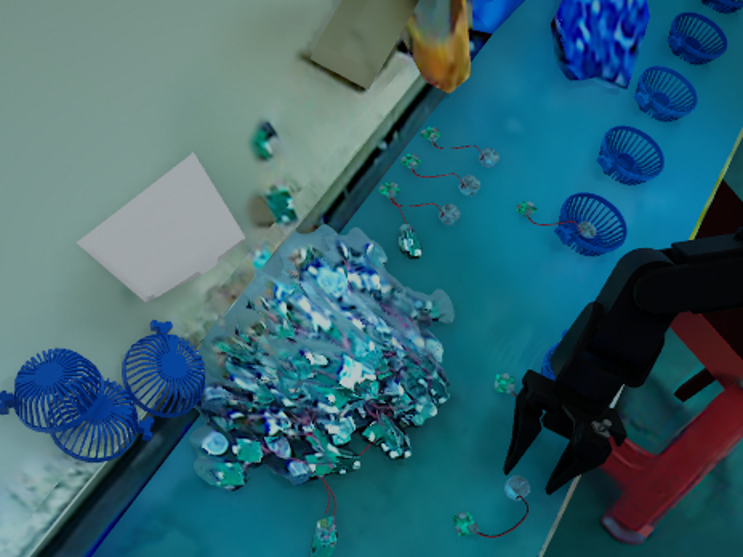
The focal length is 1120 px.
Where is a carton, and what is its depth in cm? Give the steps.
Position in the image: (346, 52)
Endpoints: (333, 12), (393, 46)
Apparent size = sqrt((393 - 333)**2 + (46 - 12)**2) = 69 px
Actual size ~ 8.6 cm
Depth = focal length * actual size / apparent size = 1120 * 8.6 / 69 = 139.6 cm
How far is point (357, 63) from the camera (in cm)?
136.2
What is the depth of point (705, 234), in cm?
177.3
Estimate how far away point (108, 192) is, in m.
1.206
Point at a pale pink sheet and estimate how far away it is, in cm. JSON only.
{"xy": [192, 242], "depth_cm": 119.2}
